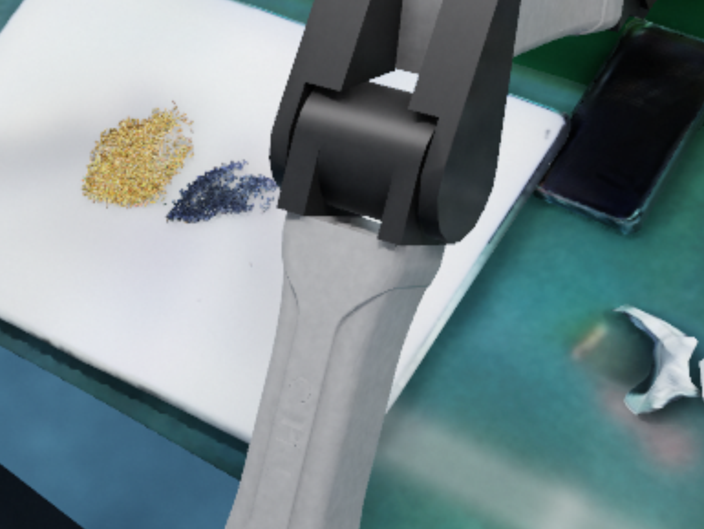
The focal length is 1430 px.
Operator: Find out if point (523,262) is farther than 81 inches from the camera
Write 1 for yes and 0 for no.
Robot: 0
Operator: Is point (320,24) nearer the camera than the white board at (6,220) is? Write 1 for yes and 0 for no.
Robot: 1
Operator: How far is the white board at (6,220) away from the black phone at (626,149)?
Robot: approx. 17.2 inches
Operator: What's the length of the vector from point (617,259) to point (509,385)?
Robot: approx. 4.2 inches
